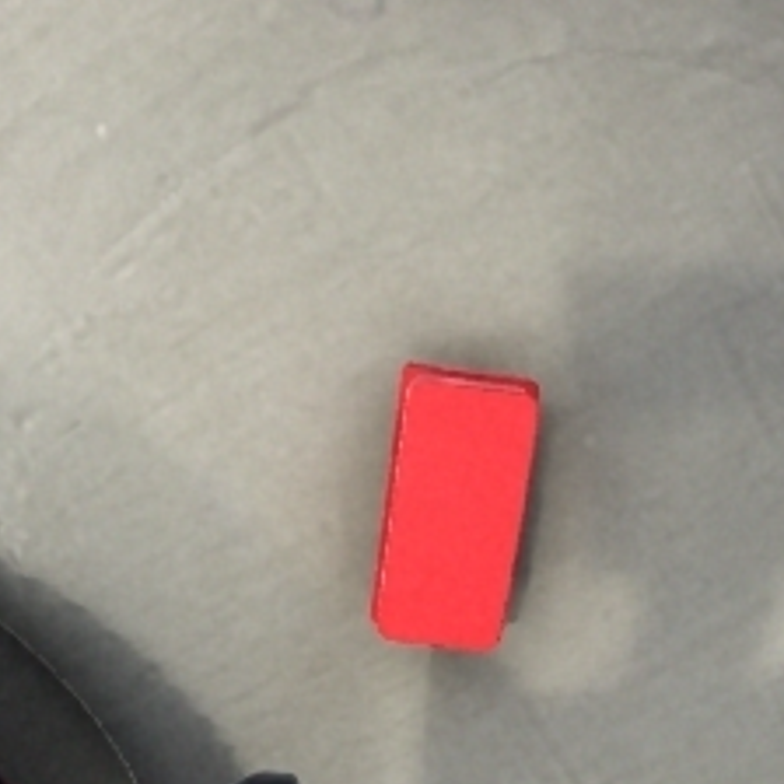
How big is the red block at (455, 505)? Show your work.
Real span ≈ 3.9 cm
Edges: (437, 646), (473, 371)
Span in pixels = √((473 − 437)² + (646 − 371)²) = 277 px
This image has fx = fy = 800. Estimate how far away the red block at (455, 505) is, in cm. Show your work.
Distance from the camera = focal length × real span ÷ span in pixels = 800 × 3.9 ÷ 277 = 11.3 cm
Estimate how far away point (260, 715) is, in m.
0.129
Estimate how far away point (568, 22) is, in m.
0.107
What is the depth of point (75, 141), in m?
0.112
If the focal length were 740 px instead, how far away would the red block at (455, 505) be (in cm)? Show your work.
Distance from the camera = focal length × real span ÷ span in pixels = 740 × 3.9 ÷ 277 = 10.4 cm
